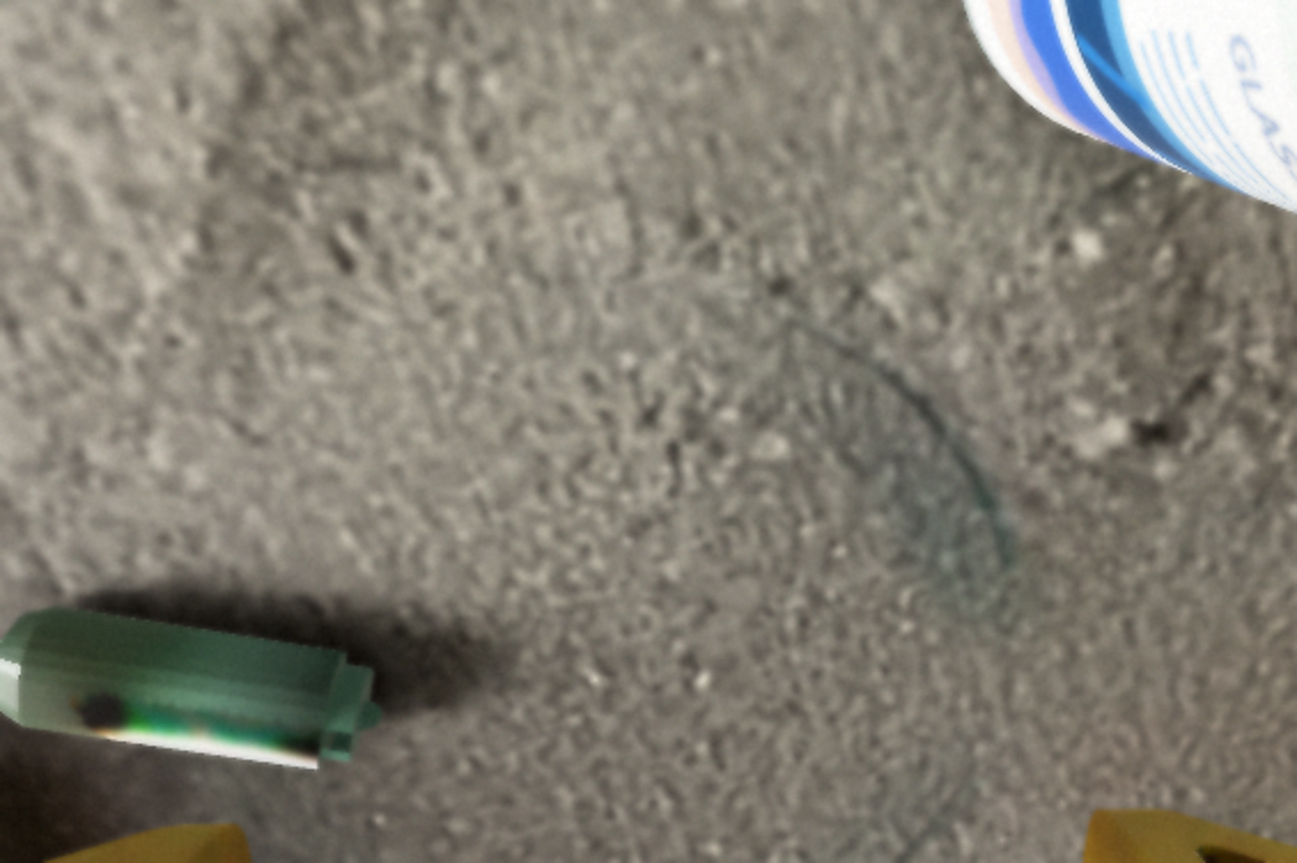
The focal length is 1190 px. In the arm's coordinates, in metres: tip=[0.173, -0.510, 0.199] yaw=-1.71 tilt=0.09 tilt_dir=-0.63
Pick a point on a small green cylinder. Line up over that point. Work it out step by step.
Small green cylinder: at (148, 698)
Spot straight below the gripper: (648, 313)
Offset right in the image: about -0.102 m
Offset up in the image: about -0.073 m
Image right, in the arm's axes = (cos(yaw), sin(yaw)) = (cos(-1.71), sin(-1.71)) = (-0.139, -0.990)
Image up, in the arm's axes = (-sin(yaw), cos(yaw)) = (0.990, -0.139)
Move = offset right * image right + offset up * image up = -0.102 * (-0.139, -0.990) + (-0.073) * (0.990, -0.139) = (-0.058, 0.111) m
Goal = tip + move = (0.173, -0.510) + (-0.058, 0.111) = (0.115, -0.399) m
Distance to move = sqrt((-0.058)^2 + 0.111^2) = 0.125 m
Lined up already (within 0.02 m)? 0.125 >= 0.02, so no
